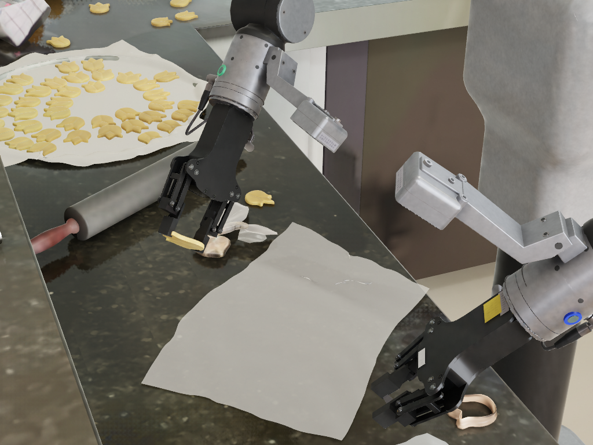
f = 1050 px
The flat greyish-white sheet located at (303, 308) appears at a camera distance of 1.30 m.
Comparing how far the tan tulip cookie cutter located at (456, 414) and the grey rolling pin located at (115, 204) are from the camera, the nearer is the tan tulip cookie cutter.
The range offset of point (108, 59) beyond point (565, 397) is 0.39 m.
In camera coordinates, point (574, 214) has a depth of 1.31 m.
